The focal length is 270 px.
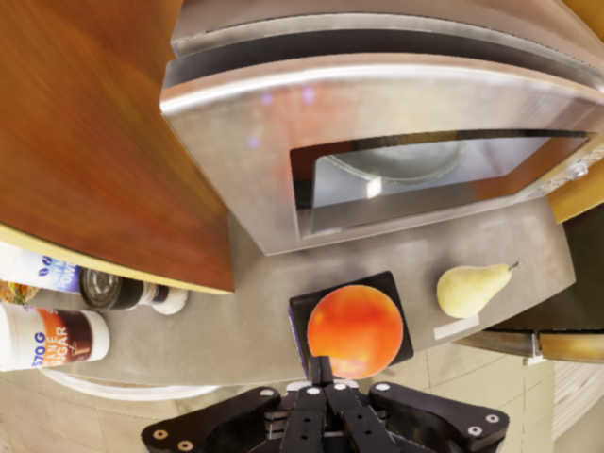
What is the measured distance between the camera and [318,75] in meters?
0.079

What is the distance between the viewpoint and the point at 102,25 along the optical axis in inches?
3.51

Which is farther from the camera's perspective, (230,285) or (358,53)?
(230,285)

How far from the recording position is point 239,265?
0.335 m

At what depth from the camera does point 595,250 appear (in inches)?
10.45

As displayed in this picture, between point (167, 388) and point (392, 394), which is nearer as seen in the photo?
point (392, 394)

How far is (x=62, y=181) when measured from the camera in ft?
0.249

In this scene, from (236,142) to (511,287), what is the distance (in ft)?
1.391

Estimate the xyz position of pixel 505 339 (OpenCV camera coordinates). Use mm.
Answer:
(552, 306, 537)

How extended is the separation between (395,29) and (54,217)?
155mm

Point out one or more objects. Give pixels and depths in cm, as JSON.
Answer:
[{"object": "pear", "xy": [472, 286], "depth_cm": 24.9}, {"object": "black box", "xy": [361, 330], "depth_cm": 19.7}]

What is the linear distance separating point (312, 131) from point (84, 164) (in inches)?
4.09

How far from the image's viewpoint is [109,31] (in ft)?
0.320

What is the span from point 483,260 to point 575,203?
226 mm

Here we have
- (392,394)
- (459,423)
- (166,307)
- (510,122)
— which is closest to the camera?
(459,423)

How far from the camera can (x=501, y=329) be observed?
0.558 metres

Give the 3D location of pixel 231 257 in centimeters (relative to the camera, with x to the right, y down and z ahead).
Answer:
(-9.1, 4.0, 33.9)

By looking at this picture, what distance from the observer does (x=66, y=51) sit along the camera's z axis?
0.068 m
